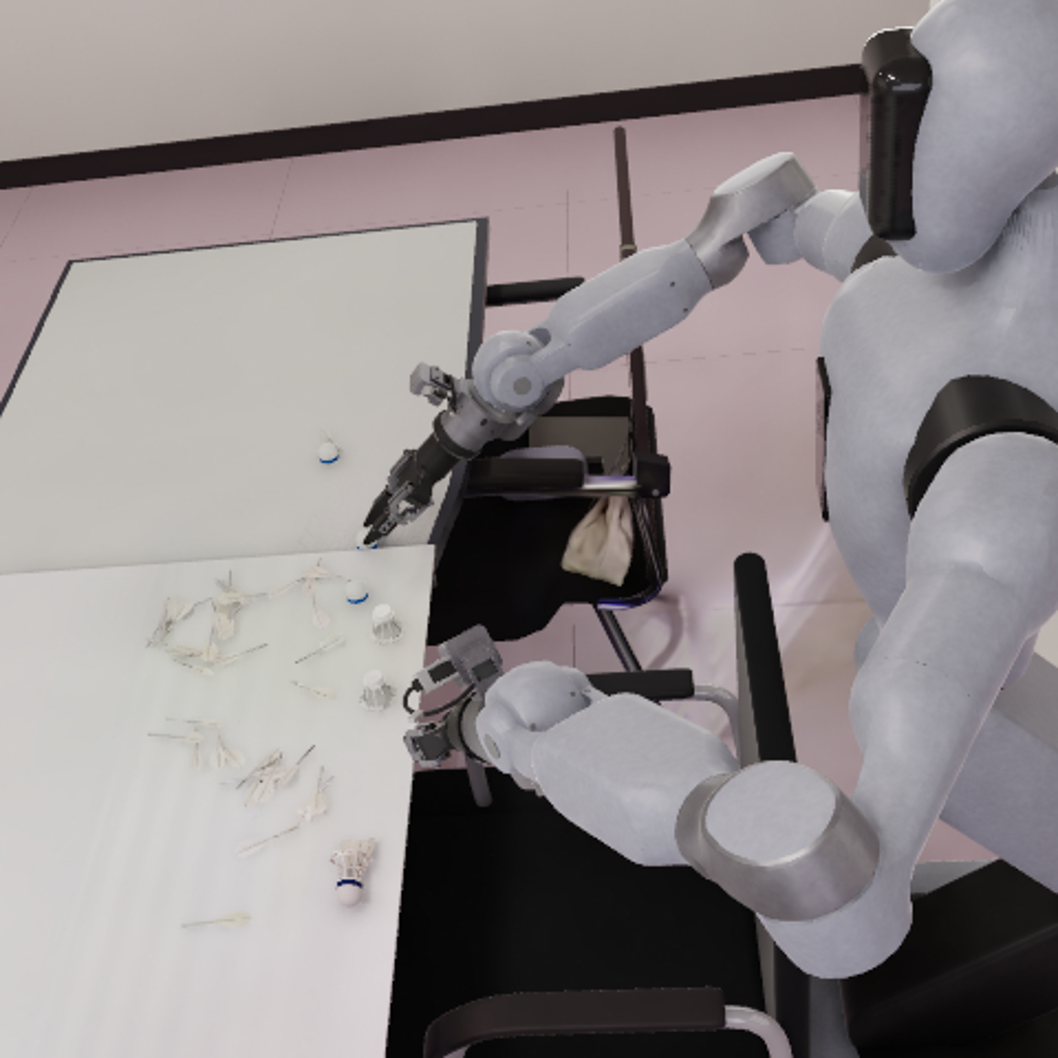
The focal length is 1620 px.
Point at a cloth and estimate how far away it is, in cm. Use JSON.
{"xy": [607, 556], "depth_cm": 234.9}
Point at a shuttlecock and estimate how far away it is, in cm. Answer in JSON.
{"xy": [358, 851], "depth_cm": 161.8}
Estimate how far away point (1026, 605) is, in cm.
113.0
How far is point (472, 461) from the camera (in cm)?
229.1
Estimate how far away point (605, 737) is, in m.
1.210
